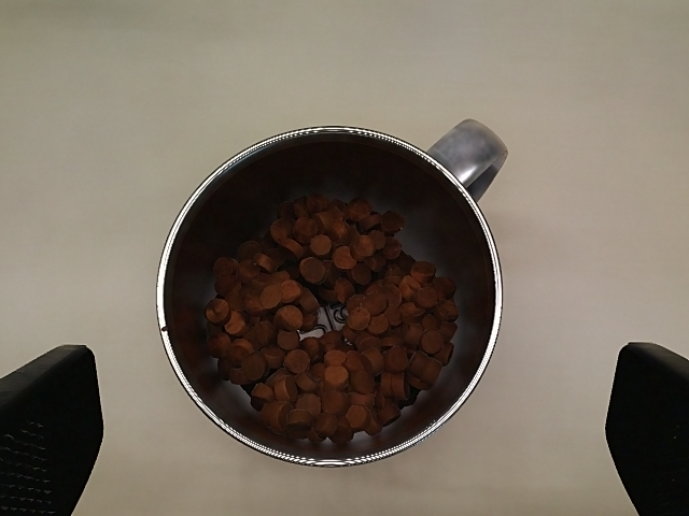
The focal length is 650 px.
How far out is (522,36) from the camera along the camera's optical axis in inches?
10.28

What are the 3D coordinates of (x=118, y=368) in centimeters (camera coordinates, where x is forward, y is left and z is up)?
(22.9, 7.9, -3.9)

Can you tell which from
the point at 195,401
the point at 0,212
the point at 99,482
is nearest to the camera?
the point at 195,401

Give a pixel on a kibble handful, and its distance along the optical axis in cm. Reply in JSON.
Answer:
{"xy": [327, 366], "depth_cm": 18.7}

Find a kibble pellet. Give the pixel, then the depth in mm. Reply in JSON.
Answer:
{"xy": [220, 306], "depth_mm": 188}

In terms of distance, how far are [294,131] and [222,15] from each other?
4.81 inches

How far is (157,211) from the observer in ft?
0.794

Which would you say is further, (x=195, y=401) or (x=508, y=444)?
(x=508, y=444)

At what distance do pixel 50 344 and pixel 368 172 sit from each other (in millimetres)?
132

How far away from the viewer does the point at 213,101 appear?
0.828 feet

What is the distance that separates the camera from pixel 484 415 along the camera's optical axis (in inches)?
8.92

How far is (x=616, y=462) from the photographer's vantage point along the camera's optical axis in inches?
4.75

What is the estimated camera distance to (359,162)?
0.592 ft

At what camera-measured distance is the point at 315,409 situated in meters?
0.178

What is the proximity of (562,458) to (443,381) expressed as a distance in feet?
0.228

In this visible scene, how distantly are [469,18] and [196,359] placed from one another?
0.586ft

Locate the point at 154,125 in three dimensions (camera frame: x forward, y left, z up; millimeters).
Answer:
(250, 73, 51)

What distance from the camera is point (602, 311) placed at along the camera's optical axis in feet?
0.773

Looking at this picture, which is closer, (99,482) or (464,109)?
(99,482)
